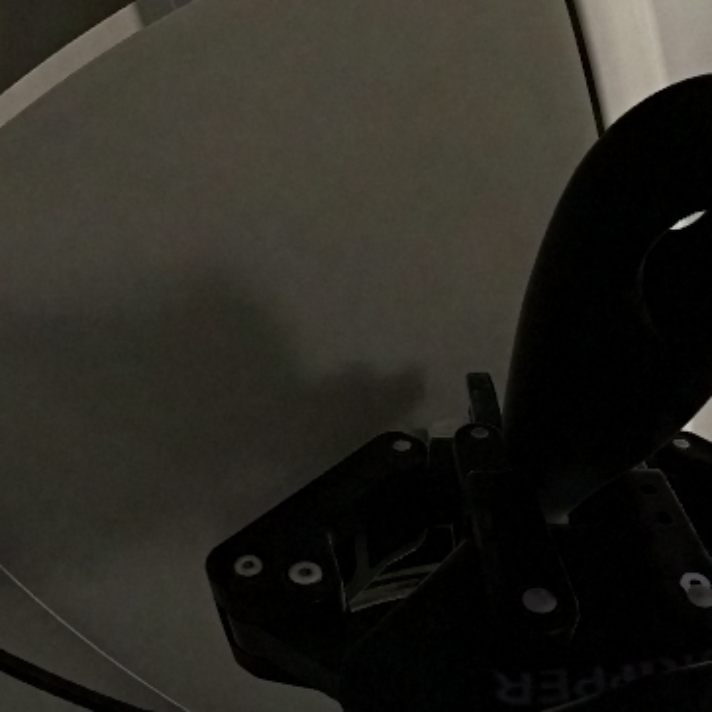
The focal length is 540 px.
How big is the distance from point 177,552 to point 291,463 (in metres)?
0.14

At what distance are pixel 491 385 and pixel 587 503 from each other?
0.149 ft

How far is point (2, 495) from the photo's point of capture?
34.6 centimetres

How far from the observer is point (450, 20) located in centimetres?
14.9

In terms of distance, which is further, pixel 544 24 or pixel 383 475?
pixel 544 24

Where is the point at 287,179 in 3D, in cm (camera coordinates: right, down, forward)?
(-2.6, -6.4, 18.9)

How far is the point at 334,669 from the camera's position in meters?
0.07

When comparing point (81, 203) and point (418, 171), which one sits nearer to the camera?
point (418, 171)

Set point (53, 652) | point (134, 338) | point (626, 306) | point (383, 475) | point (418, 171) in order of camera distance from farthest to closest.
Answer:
point (53, 652) > point (134, 338) > point (418, 171) > point (383, 475) > point (626, 306)

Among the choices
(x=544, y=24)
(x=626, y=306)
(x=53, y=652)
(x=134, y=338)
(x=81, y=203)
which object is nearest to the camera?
(x=626, y=306)

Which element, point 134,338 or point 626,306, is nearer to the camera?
point 626,306

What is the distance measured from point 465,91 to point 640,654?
16.6 centimetres

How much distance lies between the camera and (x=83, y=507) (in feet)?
1.08

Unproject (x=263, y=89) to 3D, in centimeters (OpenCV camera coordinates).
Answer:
(-3.4, -9.2, 17.1)

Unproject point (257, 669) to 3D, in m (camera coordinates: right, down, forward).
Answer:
(-0.020, 0.058, 0.087)

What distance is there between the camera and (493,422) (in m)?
0.13

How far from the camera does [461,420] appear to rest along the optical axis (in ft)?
0.46

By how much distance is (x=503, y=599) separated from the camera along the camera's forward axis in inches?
2.71

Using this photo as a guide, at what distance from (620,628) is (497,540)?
25mm

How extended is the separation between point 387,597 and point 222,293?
5.31 inches

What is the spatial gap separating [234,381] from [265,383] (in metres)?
0.01

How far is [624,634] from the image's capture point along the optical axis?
66 mm

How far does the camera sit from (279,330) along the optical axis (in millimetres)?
226
